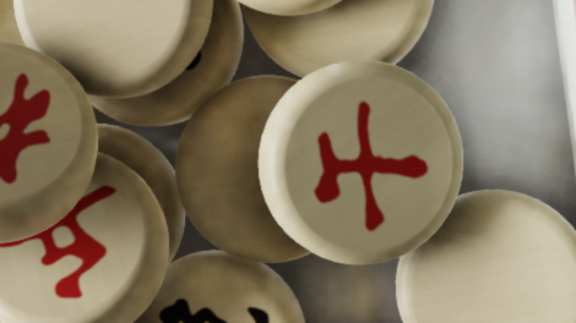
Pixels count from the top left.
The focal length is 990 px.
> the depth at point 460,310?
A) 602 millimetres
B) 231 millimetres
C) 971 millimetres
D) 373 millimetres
B
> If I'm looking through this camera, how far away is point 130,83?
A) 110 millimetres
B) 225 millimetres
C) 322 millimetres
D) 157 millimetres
B
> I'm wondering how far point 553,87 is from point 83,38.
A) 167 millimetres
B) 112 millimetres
B
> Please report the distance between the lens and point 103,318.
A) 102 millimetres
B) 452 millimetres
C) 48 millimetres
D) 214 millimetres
D
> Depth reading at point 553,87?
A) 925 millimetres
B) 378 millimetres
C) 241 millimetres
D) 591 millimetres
C
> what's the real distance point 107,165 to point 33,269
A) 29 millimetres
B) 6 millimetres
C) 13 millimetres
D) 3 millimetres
A
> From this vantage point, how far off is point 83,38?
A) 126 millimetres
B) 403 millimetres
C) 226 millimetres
C
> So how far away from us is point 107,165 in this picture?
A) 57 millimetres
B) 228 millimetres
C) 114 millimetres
B
